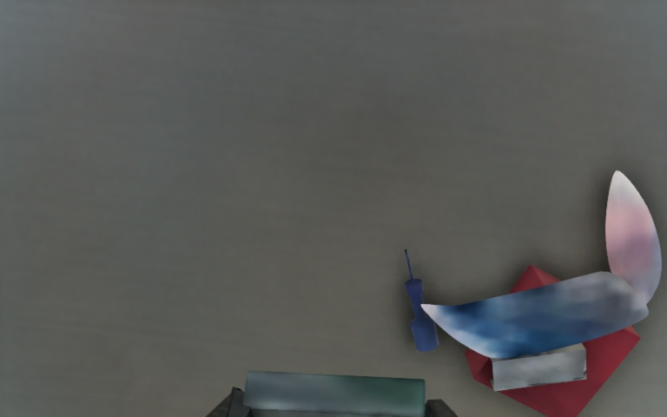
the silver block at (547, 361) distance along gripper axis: 7.2 cm
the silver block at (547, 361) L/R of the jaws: Right
